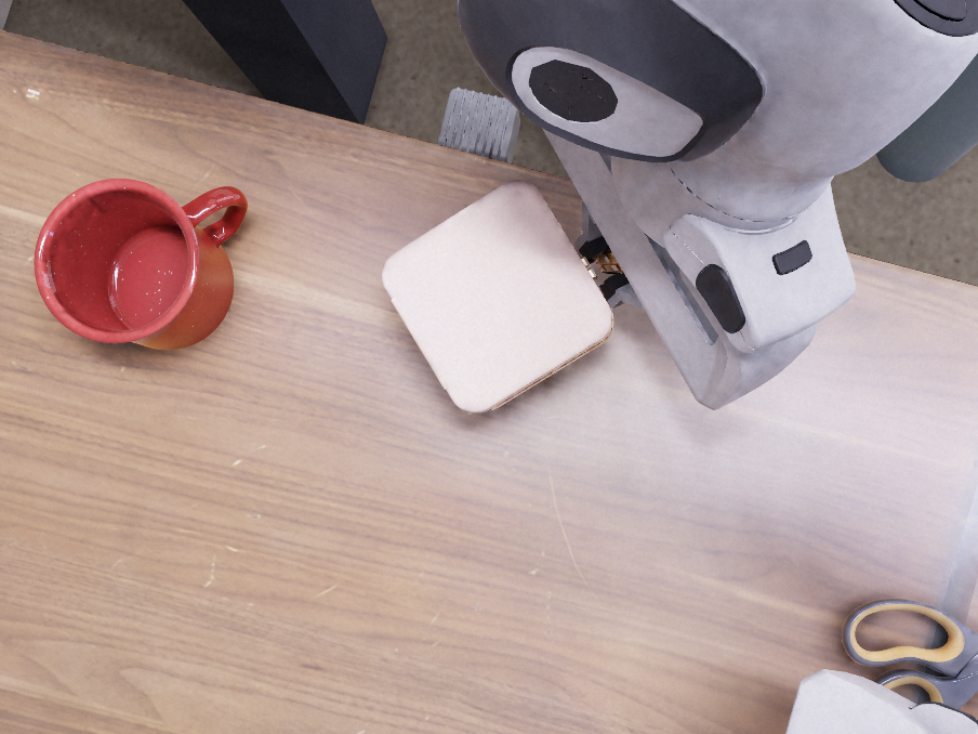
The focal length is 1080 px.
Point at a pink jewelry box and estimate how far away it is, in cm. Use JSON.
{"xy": [507, 299], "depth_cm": 57.9}
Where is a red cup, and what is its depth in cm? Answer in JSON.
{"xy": [134, 272], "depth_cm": 67.8}
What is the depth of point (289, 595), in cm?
66.5
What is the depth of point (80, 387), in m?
0.678
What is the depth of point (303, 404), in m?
0.673
